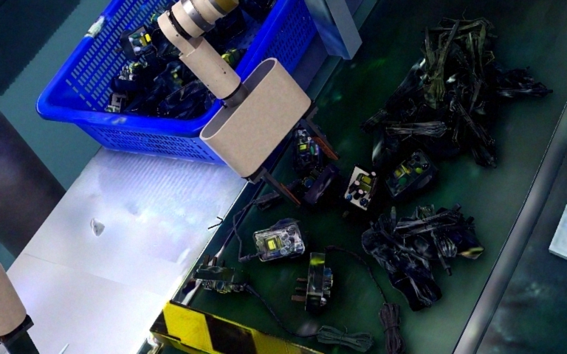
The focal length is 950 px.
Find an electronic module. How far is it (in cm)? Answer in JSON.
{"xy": [291, 229], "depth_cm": 133.7}
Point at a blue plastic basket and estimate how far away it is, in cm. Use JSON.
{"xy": [59, 101], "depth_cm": 161.9}
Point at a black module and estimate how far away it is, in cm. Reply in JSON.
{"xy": [310, 199], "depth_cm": 137.7}
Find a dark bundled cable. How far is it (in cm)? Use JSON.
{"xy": [391, 310], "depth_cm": 122.1}
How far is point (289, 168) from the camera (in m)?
1.494
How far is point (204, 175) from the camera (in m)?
1.544
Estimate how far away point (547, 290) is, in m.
1.178
